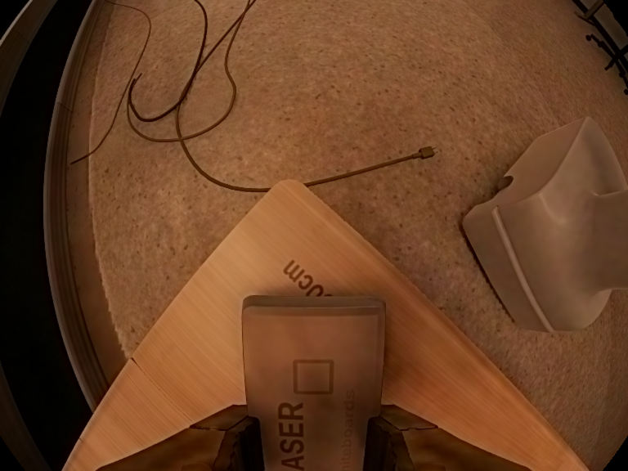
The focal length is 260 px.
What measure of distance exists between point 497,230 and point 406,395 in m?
0.46

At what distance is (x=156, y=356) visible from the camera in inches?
4.79

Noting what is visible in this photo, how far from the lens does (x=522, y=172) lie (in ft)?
1.47

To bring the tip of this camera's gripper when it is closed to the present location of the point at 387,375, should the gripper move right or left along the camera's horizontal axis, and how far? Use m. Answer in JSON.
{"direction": "right", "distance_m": 0.040}

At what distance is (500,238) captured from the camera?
1.416ft

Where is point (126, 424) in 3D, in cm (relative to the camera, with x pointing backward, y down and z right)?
(-11.4, 13.7, -13.6)

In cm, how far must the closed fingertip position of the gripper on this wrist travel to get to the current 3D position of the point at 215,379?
5.9

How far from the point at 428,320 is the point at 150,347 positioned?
16.2cm

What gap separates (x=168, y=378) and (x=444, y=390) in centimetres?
16.5

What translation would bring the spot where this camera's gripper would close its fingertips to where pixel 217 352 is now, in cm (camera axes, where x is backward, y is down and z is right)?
(-2.4, -2.0, -5.3)

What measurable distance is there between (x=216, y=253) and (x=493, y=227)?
525 millimetres

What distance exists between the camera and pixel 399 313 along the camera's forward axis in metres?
0.13

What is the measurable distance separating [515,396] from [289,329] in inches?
6.97

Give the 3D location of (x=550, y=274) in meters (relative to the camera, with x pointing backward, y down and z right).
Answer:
(-0.339, 0.074, 0.453)

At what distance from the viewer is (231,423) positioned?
0.213ft

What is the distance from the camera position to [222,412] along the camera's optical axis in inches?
2.90

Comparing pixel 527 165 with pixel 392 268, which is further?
pixel 527 165

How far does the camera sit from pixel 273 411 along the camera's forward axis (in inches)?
2.93

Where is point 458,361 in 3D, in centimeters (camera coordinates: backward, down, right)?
(-12.2, 7.4, 8.5)

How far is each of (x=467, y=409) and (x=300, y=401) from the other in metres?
0.12

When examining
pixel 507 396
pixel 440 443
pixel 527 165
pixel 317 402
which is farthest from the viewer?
pixel 527 165

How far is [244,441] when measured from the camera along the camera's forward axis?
2.38 inches

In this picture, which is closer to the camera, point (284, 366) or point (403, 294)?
point (284, 366)

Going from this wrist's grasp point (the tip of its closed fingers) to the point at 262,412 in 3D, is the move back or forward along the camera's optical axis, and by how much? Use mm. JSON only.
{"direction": "back", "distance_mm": 25}

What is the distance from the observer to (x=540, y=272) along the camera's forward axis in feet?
1.18

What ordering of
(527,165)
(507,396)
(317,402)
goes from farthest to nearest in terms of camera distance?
(527,165) > (507,396) > (317,402)

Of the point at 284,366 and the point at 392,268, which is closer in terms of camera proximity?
the point at 284,366
